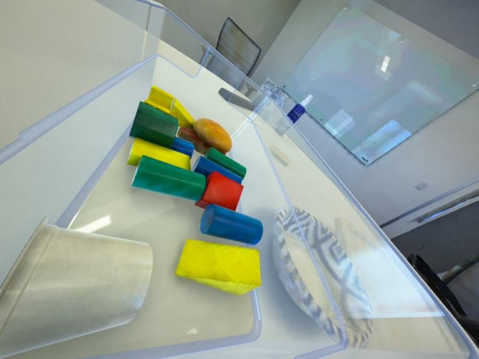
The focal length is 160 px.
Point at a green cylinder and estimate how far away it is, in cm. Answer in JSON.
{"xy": [186, 187], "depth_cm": 15.2}
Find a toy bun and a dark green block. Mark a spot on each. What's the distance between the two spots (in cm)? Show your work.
Toy bun: pixel (210, 138), depth ≈ 24.2 cm
Dark green block: pixel (149, 117), depth ≈ 16.6 cm
Gap in the image plane ≈ 4.8 cm
Depth gap = 24.2 - 16.6 = 7.6 cm
Total distance = √(gap in the image plane² + depth gap²) = √(4.8² + 7.6²) = 9.0 cm
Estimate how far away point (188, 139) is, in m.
0.24
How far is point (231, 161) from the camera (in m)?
0.23
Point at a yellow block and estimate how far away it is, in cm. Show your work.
Position in the image: (232, 262)
Opposite edges: (178, 262), (260, 274)
Size in the image = √((260 - 178)² + (274 - 262)²) = 83 px
Physical size ≈ 6.5 cm
Distance = focal length × physical size / size in the image = 160 × 6.5 / 83 = 12.5 cm
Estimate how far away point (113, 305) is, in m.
0.07
